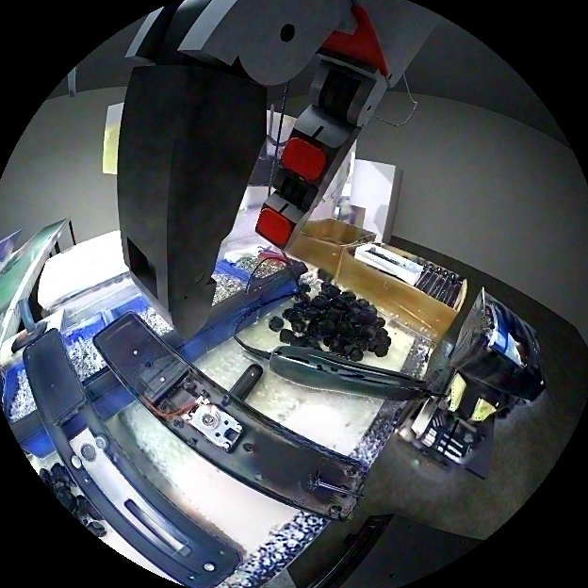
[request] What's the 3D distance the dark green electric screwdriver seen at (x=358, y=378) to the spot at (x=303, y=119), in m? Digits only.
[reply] 0.283
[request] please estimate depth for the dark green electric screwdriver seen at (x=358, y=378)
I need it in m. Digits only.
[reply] 0.256
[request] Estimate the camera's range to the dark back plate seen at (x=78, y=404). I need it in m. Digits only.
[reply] 0.125
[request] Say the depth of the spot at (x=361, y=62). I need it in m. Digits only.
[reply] 0.068
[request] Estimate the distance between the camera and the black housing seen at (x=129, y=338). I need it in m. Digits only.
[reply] 0.200
